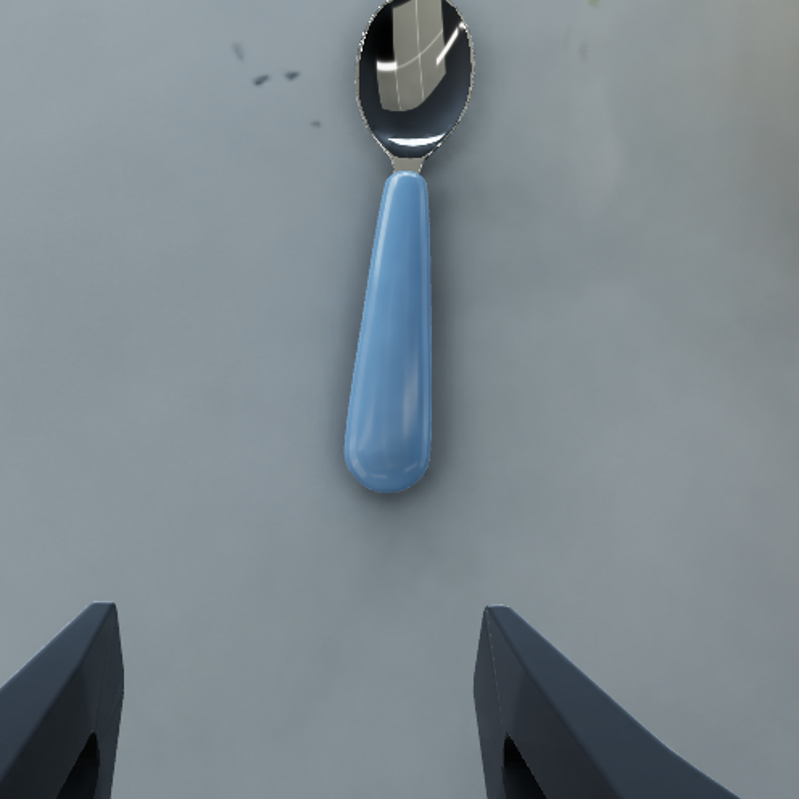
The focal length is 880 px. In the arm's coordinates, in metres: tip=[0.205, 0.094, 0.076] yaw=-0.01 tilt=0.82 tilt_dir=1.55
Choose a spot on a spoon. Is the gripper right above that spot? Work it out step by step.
Spoon: at (400, 81)
Spot straight below the gripper: (288, 660)
Offset right in the image ~ 0.028 m
Offset up in the image ~ 0.150 m
Image right, in the arm's axes = (cos(yaw), sin(yaw)) = (cos(-0.01), sin(-0.01)) = (1.000, -0.010)
Image up, in the arm's axes = (-sin(yaw), cos(yaw)) = (0.010, 1.000)
Move = offset right * image right + offset up * image up = 0.028 * (1.000, -0.010) + 0.150 * (0.010, 1.000) = (0.030, 0.150) m
Goal = tip + move = (0.205, 0.094) + (0.030, 0.150) = (0.235, 0.244) m
Distance to move = sqrt(0.030**2 + 0.150**2) = 0.153 m
Lined up (within 0.02 m)? 0.153 >= 0.02, so no
